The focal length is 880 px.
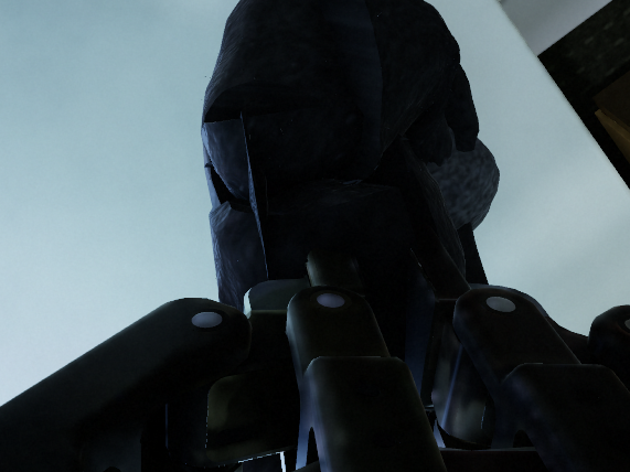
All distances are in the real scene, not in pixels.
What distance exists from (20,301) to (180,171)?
0.276ft

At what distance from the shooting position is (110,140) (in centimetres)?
30.9

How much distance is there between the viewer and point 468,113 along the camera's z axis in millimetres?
186

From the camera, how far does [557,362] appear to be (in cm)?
11.6

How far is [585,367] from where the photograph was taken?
0.107 meters

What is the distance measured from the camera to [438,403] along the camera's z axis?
0.140 m

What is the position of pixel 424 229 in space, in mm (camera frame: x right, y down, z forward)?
(20, -1, 163)

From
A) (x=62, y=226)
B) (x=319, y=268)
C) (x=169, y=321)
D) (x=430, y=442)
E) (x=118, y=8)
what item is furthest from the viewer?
(x=62, y=226)

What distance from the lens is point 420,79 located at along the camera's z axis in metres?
0.164

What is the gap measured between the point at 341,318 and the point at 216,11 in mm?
195

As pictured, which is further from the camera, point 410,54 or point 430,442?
point 410,54

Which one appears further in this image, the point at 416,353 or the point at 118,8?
the point at 118,8

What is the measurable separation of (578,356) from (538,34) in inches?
14.76

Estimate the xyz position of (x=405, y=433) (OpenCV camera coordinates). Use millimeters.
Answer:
(9, 20, 92)

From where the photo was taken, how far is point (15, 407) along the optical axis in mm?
96

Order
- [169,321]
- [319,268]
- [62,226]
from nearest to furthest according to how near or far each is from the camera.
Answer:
[169,321]
[319,268]
[62,226]

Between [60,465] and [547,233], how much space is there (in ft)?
0.904

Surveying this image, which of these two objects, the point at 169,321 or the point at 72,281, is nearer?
the point at 169,321

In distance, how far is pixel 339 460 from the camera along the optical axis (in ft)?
0.285

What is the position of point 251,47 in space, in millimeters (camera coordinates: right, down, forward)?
(-12, -36, 168)

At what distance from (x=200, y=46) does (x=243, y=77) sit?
0.465 feet

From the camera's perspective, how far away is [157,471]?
12.3 centimetres
